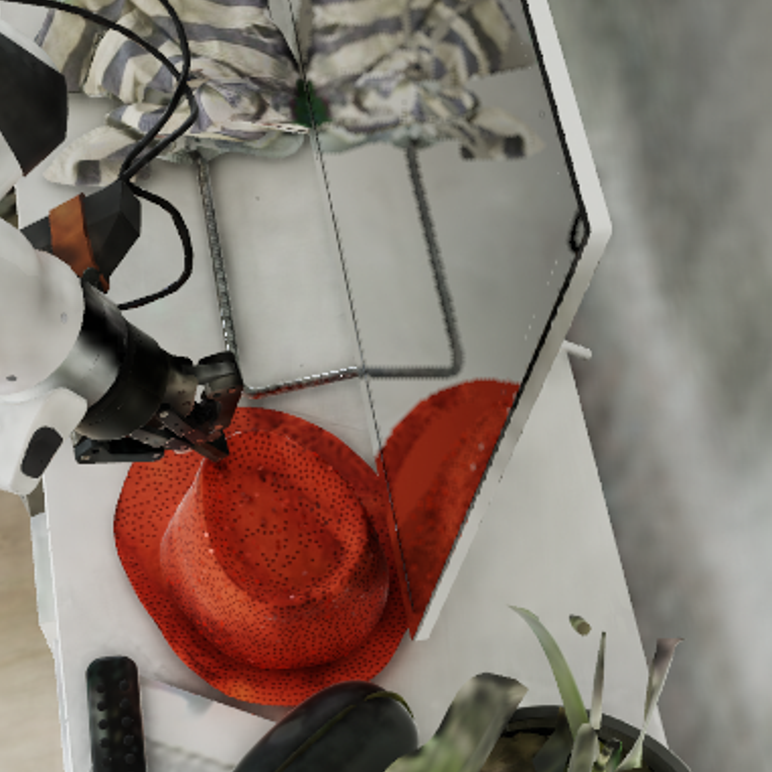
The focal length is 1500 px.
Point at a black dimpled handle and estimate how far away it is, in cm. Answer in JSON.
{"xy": [110, 700], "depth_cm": 110.4}
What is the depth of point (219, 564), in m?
1.090
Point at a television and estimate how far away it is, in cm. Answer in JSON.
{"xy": [450, 272], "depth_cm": 90.1}
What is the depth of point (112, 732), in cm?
109.3
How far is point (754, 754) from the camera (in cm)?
127.6
